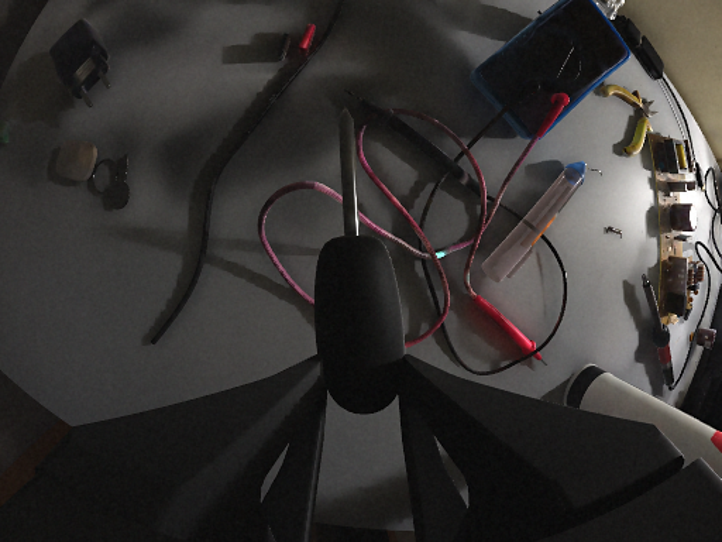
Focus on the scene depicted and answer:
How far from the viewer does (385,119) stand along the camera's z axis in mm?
176

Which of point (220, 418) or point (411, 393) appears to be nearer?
point (220, 418)

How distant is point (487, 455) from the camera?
0.029m

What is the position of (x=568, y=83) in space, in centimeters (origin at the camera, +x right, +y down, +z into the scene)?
(14.4, -12.9, 15.4)

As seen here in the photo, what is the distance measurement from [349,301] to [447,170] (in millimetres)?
147

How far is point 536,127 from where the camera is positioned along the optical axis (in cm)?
17.4

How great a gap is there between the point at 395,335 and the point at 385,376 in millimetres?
12

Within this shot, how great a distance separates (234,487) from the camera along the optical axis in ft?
0.085

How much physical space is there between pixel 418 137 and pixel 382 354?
5.93 inches

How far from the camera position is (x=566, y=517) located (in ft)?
0.048

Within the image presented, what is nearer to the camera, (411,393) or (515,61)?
(411,393)

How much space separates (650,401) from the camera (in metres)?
0.156

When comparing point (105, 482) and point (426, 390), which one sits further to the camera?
point (426, 390)

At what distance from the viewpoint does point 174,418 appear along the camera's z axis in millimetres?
31

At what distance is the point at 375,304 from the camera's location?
77 mm

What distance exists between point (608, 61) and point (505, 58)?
8.5cm

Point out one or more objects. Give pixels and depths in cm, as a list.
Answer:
- black screwdriver (367, 383): 7.9 cm
- circuit board (667, 177): 23.4 cm
- blue multimeter (546, 62): 14.9 cm
- solder wire tube (556, 199): 19.3 cm
- black charger (89, 57): 12.3 cm
- black probe (412, 134): 18.1 cm

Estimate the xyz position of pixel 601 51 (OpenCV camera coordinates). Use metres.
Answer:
(0.172, -0.157, 0.134)
